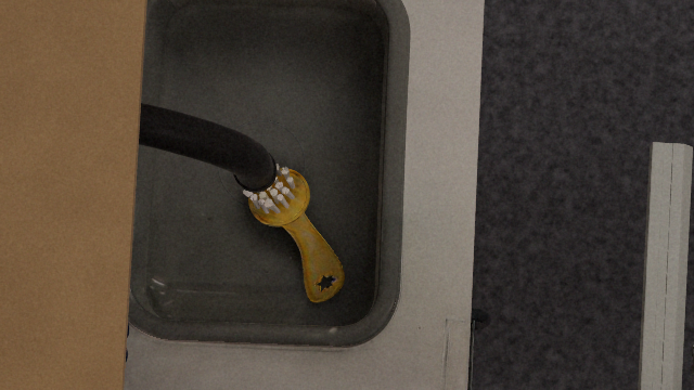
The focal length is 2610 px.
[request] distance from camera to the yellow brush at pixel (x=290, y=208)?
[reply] 171 cm
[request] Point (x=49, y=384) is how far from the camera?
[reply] 122 cm
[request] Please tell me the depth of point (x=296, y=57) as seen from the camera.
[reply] 174 cm
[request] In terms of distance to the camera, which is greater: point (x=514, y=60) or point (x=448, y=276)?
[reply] Point (x=514, y=60)
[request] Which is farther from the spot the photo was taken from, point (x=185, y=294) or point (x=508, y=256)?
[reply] Point (x=508, y=256)
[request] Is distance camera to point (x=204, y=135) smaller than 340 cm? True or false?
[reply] True
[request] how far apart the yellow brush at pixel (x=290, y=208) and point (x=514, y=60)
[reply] 65 cm
